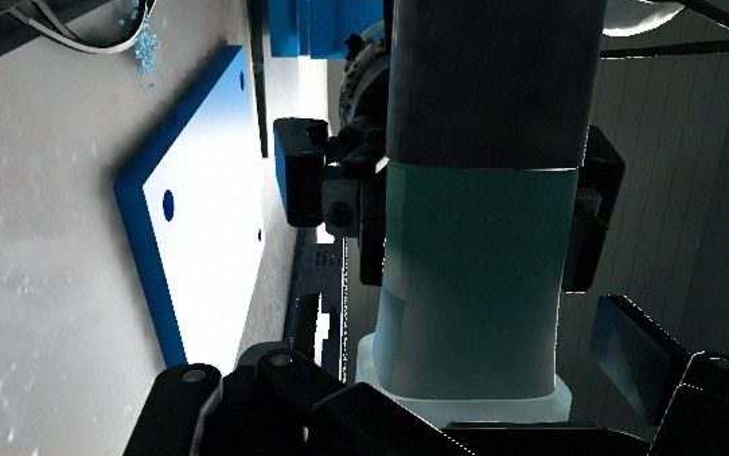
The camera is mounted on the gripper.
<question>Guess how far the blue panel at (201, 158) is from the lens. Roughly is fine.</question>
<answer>approximately 0.56 m</answer>
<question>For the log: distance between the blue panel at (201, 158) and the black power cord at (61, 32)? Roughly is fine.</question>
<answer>approximately 0.24 m</answer>
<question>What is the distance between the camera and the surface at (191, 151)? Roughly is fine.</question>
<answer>approximately 0.53 m</answer>
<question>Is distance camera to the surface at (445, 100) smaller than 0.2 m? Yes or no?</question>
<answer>yes</answer>
